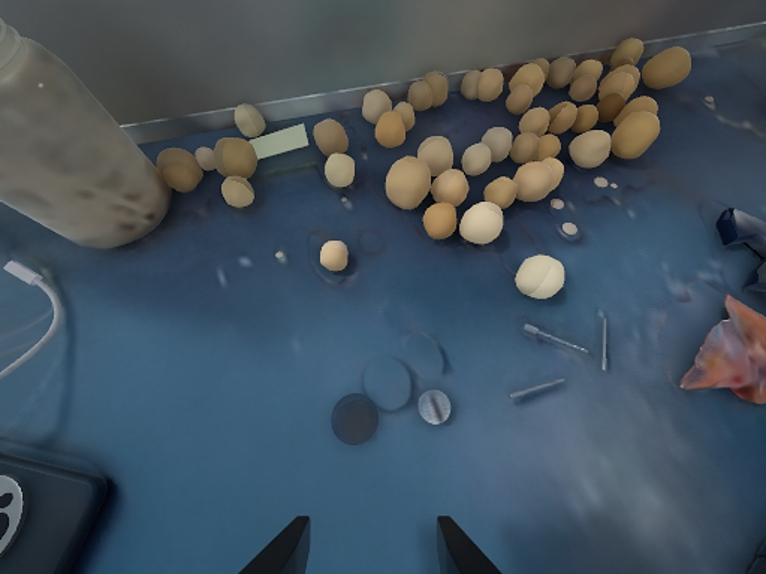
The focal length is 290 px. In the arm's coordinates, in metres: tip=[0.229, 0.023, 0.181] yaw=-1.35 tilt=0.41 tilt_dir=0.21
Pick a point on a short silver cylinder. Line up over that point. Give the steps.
Short silver cylinder: pixel (436, 402)
Going straight down, the gripper lands at: (376, 480)
Gap right in the picture ≈ 0.036 m
Gap up in the picture ≈ 0.042 m
Picture right, in the arm's axes = (cos(yaw), sin(yaw)) = (cos(-1.35), sin(-1.35)) = (0.219, -0.976)
Picture up, in the arm's axes = (-sin(yaw), cos(yaw)) = (0.976, 0.219)
Move = gap right · picture right + gap up · picture up = 0.036 · (0.219, -0.976) + 0.042 · (0.976, 0.219) = (0.049, -0.026) m
New position = tip + move = (0.229, 0.023) + (0.049, -0.026) = (0.278, -0.003) m
Distance to move = √(0.049² + (-0.026)²) = 0.055 m
Lined up before the move (within 0.02 m)? 0.055 ≥ 0.02, so no
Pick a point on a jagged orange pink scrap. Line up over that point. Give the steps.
Jagged orange pink scrap: pixel (730, 352)
Going straight down, the gripper lands at: (376, 480)
Gap right in the picture ≈ 0.229 m
Gap up in the picture ≈ 0.074 m
Picture right, in the arm's axes = (cos(yaw), sin(yaw)) = (cos(-1.35), sin(-1.35)) = (0.219, -0.976)
Picture up, in the arm's axes = (-sin(yaw), cos(yaw)) = (0.976, 0.219)
Move = gap right · picture right + gap up · picture up = 0.229 · (0.219, -0.976) + 0.074 · (0.976, 0.219) = (0.122, -0.207) m
New position = tip + move = (0.229, 0.023) + (0.122, -0.207) = (0.351, -0.184) m
Distance to move = √(0.122² + (-0.207)²) = 0.240 m
Lined up before the move (within 0.02 m)? 0.240 ≥ 0.02, so no
